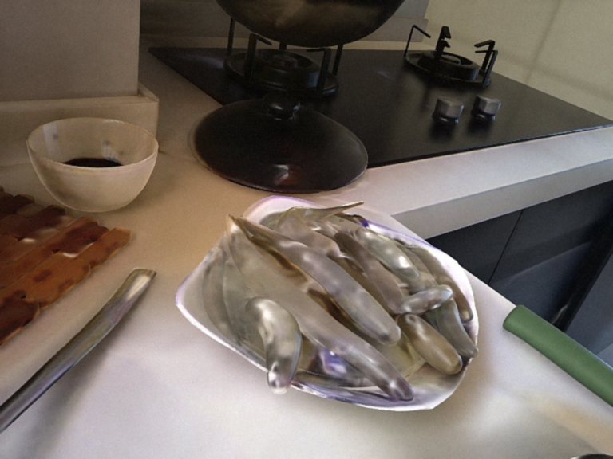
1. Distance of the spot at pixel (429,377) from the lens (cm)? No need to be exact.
29 cm
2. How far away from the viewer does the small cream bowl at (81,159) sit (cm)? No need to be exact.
47 cm
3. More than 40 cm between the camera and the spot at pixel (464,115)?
Yep
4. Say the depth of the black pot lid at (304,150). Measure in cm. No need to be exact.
54 cm
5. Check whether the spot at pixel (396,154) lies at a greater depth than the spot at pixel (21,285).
Yep
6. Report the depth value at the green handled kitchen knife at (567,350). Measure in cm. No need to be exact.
37 cm
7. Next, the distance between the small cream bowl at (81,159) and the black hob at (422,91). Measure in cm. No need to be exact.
62 cm
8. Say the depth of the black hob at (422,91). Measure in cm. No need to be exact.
91 cm
